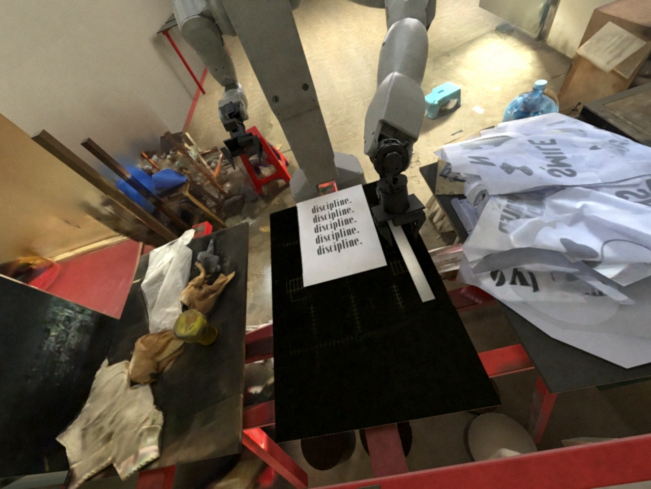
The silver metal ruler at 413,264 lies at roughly 608 mm from the camera.
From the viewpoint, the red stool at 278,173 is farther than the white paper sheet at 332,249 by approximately 1609 mm.
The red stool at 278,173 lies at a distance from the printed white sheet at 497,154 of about 1905 mm.
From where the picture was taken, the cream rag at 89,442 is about 562 mm away.
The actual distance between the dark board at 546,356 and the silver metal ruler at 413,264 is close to 277 mm.
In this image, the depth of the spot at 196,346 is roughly 649 mm.
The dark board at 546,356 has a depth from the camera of 450 mm.
